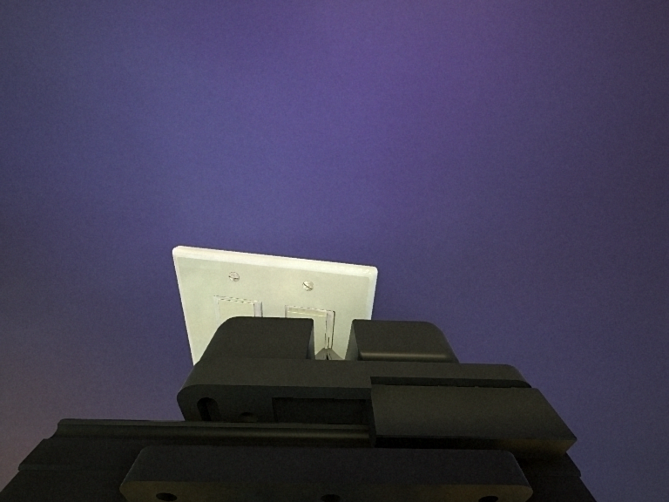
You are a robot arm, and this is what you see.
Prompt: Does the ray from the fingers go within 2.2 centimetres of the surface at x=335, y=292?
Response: Nope

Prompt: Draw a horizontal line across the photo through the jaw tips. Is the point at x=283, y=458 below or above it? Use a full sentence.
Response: In the photo, the point at x=283, y=458 is below the jaw tips.

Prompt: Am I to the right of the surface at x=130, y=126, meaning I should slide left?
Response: Yep

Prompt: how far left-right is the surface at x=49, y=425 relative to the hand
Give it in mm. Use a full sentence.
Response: The TCP must translate sideways to align with the surface at x=49, y=425, by 284 millimetres left.

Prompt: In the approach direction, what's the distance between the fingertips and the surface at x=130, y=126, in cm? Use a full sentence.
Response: Along the tool axis, the surface at x=130, y=126 sits beyond the tool tip by 3.7 centimetres.

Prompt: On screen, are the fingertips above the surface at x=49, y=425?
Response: Yep.

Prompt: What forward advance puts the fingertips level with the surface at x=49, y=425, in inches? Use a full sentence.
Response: In the pointing direction, the distance still to close between the jaws and the surface at x=49, y=425 is 1.2 inches.

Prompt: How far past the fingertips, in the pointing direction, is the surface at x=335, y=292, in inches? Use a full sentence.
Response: Measured along the approach axis, the fingertips are short of the surface at x=335, y=292 by 0.3 inches.

